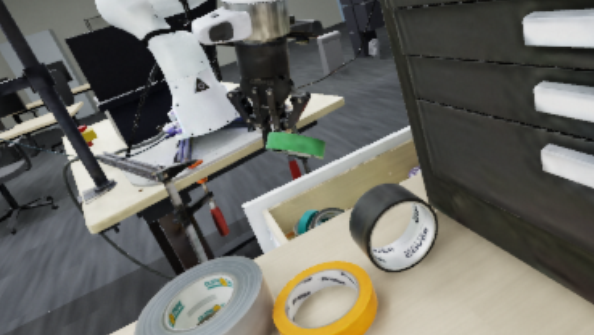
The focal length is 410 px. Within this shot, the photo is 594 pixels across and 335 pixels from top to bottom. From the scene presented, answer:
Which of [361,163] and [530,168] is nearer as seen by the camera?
[530,168]

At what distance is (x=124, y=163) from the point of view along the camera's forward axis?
3.559 ft

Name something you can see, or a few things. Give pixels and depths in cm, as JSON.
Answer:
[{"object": "large grey duct tape", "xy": [243, 285], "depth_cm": 45.0}, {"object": "green tape", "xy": [300, 147], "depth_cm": 59.9}, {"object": "black tape", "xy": [414, 248], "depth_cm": 46.3}, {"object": "orange tape", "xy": [297, 290], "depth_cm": 45.8}]

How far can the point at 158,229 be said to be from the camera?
1.977 meters

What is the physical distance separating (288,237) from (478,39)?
0.624 metres

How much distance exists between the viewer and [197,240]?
989 millimetres

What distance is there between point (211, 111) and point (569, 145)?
86.3 cm

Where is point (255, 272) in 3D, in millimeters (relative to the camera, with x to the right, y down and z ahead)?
(-45, 116, 463)

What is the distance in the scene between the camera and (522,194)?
0.346 meters

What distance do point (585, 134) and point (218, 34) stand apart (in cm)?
42.5

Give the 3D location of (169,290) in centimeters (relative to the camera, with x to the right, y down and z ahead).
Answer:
(-14.3, 14.1, 49.1)

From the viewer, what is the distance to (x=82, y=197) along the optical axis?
106.4 cm

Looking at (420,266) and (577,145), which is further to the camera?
(420,266)

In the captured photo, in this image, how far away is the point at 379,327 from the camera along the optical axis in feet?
1.299

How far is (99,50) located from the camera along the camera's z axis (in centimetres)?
125.7

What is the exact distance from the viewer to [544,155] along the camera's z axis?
289 mm

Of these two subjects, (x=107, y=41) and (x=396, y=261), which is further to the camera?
(x=107, y=41)
